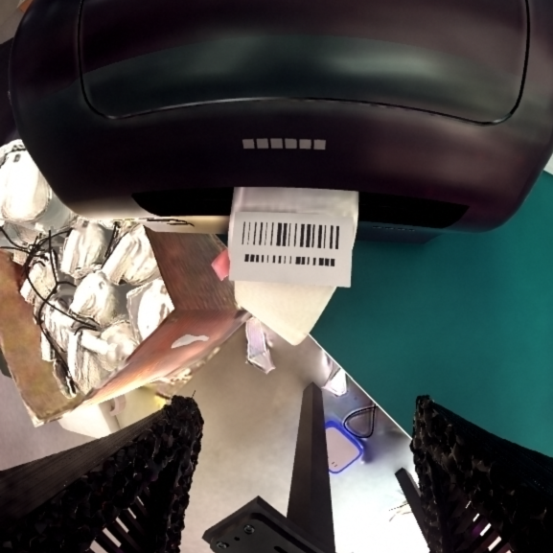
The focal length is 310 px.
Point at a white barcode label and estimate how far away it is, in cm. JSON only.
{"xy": [258, 252], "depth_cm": 13.9}
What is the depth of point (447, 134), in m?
0.086
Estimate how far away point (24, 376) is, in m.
0.484
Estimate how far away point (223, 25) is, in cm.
6.2
